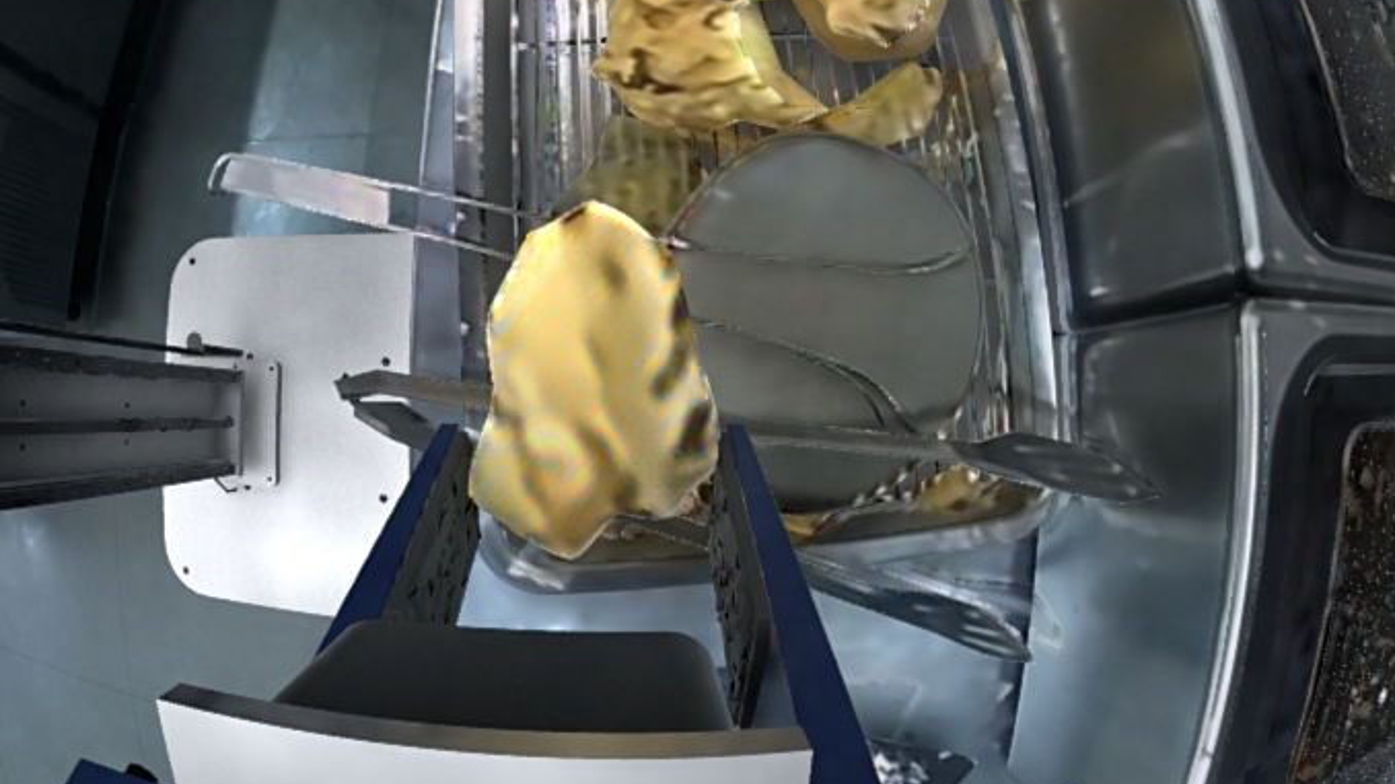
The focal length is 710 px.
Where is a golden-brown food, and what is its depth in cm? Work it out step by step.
Location: (632, 418)
Edge pixels: (583, 551), (623, 212)
Size in pixels = sqrt((623 - 583)^2 + (551 - 212)^2) = 341 px
True size: about 6.3 cm
Distance from the camera = focal length * true size / size in pixels = 710 * 6.3 / 341 = 13.1 cm
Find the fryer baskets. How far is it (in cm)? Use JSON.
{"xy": [1365, 21], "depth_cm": 19.7}
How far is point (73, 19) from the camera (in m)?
0.912
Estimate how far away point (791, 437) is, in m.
0.257
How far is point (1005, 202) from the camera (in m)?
0.318
